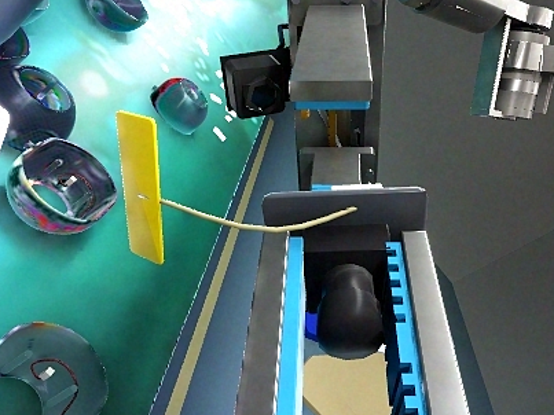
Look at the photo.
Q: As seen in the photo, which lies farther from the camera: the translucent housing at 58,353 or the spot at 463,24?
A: Measured from the camera, the farther of the translucent housing at 58,353 and the spot at 463,24 is the spot at 463,24.
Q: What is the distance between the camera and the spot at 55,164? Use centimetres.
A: The spot at 55,164 lies at roughly 36.2 centimetres from the camera.
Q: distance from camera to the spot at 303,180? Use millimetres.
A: In this image, the depth of the spot at 303,180 is roughly 238 millimetres.
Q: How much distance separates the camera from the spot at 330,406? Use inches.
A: The distance from the camera to the spot at 330,406 is 74.9 inches.
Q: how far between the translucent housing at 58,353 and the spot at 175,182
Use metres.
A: Taking depth into account, the translucent housing at 58,353 and the spot at 175,182 are 0.254 metres apart.
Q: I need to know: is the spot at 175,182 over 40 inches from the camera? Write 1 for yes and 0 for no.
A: 0
